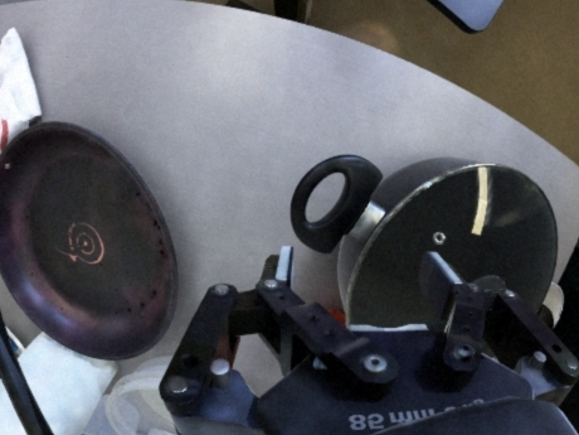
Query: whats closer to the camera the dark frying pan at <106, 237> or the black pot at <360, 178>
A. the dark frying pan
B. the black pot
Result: B
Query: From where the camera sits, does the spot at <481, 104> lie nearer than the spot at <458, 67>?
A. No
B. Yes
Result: B
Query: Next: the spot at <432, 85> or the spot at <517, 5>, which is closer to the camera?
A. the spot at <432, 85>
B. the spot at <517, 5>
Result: A
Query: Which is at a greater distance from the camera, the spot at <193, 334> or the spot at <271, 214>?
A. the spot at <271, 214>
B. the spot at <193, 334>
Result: A
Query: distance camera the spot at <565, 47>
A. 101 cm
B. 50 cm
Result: A
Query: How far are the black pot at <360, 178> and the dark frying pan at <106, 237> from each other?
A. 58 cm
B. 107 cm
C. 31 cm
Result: C
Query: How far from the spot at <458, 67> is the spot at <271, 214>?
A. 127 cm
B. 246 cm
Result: A
